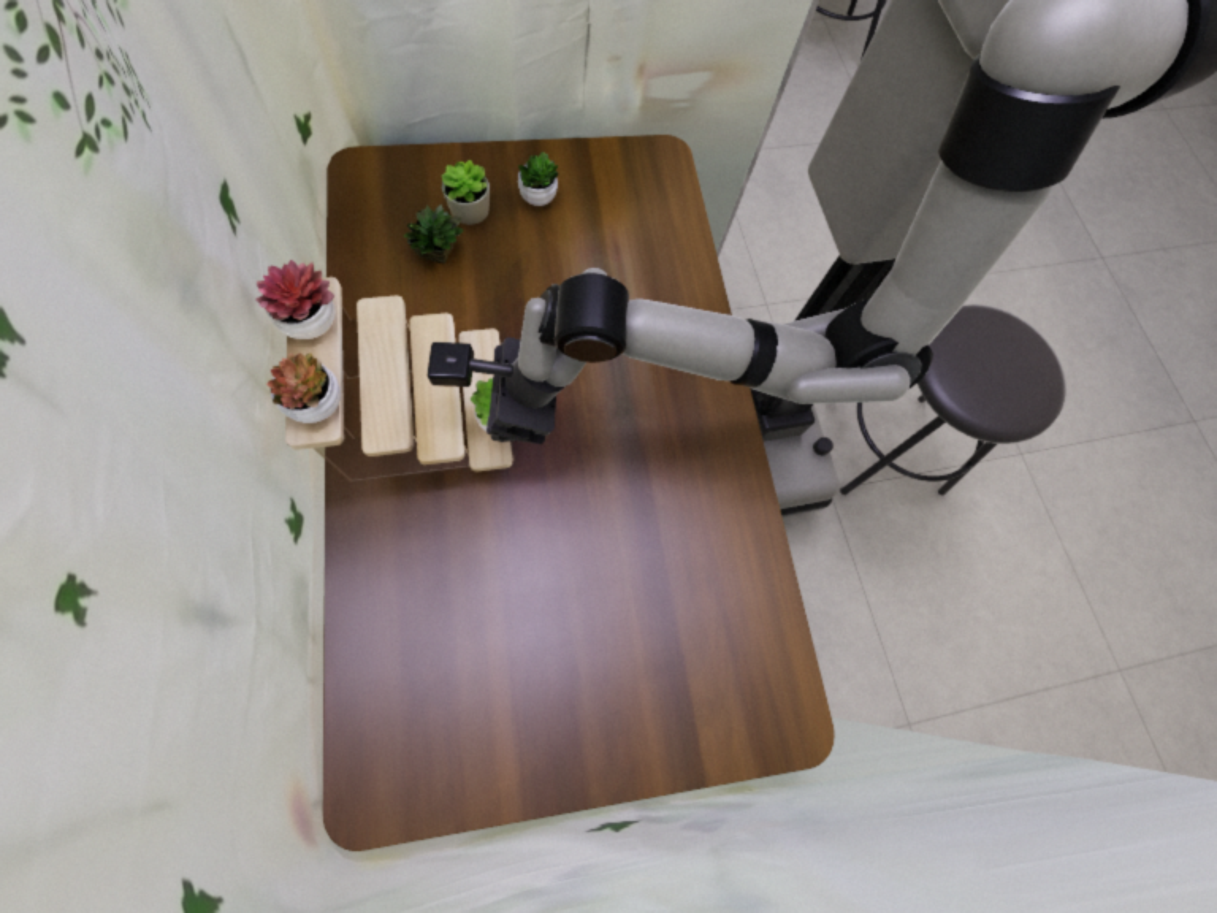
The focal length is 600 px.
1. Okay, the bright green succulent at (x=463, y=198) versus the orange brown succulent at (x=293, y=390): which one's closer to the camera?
orange brown succulent
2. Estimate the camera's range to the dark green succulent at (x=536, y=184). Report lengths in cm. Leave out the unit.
91.0
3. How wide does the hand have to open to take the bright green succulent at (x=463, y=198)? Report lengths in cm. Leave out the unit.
7.0
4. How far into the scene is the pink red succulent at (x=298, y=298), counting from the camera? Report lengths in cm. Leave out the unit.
60.7
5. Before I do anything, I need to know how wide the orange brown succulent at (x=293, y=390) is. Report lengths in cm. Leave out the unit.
6.7
